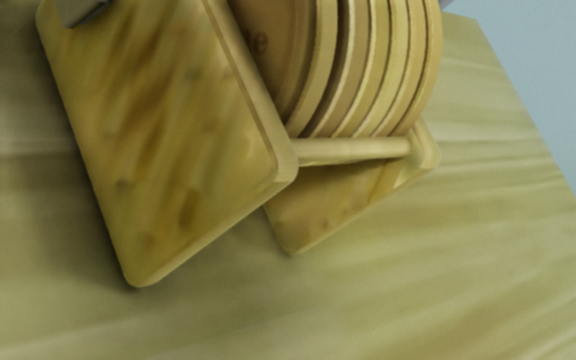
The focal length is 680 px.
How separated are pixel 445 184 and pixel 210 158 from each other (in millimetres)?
213

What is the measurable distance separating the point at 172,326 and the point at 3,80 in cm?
9.2

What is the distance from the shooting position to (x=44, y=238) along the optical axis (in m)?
0.192

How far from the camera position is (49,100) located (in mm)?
217

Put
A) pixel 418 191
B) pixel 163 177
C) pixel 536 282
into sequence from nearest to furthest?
pixel 163 177
pixel 418 191
pixel 536 282

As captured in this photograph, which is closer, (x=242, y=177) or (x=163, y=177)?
(x=242, y=177)

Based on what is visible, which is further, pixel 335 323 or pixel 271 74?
pixel 335 323

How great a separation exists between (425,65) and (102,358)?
0.123m

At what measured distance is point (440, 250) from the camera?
0.324 meters

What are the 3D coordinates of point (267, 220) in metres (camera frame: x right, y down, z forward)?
(-0.008, 0.015, 0.256)

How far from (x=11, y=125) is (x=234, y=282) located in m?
0.087

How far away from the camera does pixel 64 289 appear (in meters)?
0.189

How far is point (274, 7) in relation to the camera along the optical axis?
0.550ft

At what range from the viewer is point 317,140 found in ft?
0.582

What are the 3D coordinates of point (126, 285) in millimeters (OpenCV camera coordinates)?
(-48, 31, 202)

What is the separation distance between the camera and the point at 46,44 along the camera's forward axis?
0.727ft

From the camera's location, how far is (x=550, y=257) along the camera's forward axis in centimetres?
39.7
